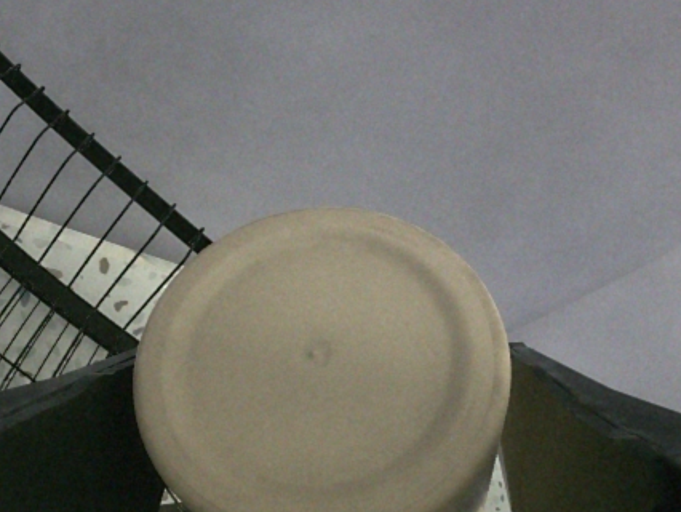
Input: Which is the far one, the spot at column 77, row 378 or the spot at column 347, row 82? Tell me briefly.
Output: My answer is the spot at column 347, row 82.
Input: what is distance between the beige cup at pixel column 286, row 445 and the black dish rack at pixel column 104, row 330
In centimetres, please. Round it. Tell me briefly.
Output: ~44 cm
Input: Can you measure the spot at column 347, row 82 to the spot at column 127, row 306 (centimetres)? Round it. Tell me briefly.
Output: Roughly 33 cm.
